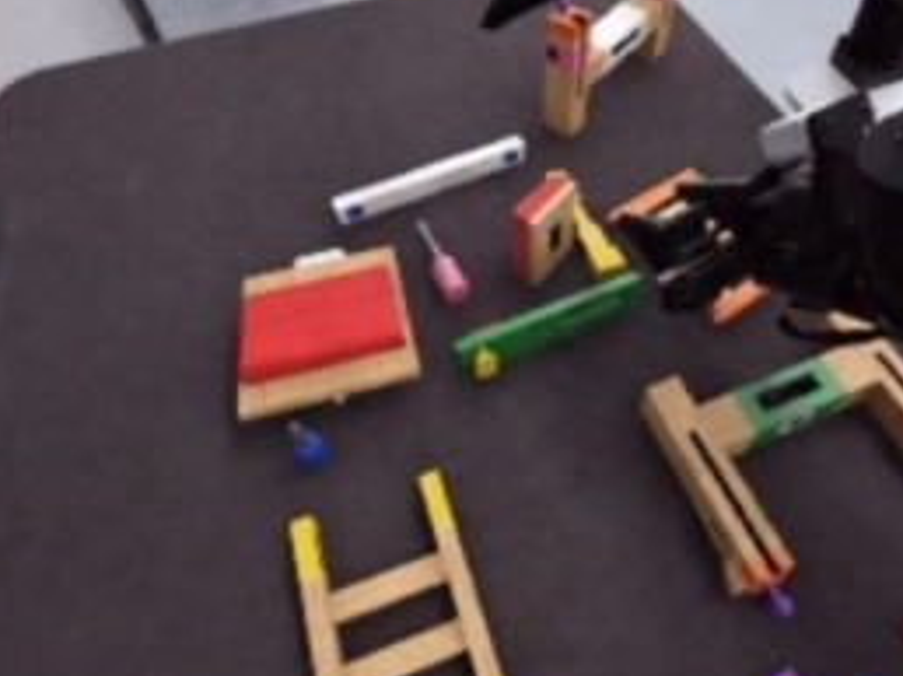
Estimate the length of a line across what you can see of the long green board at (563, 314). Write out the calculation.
Physical size ≈ 14.5 cm
Edges: (458, 363), (643, 279)
Apparent size = √((643 − 458)² + (363 − 279)²) = 203 px
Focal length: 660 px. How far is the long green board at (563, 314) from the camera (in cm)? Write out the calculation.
Distance = focal length × physical size / apparent size = 660 × 14.5 / 203 = 47.1 cm
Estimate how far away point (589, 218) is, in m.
0.557
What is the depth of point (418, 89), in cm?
66.2
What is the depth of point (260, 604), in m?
0.386
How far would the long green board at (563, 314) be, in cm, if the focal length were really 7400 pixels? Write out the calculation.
Distance = focal length × physical size / apparent size = 7400 × 14.5 / 203 = 528.6 cm
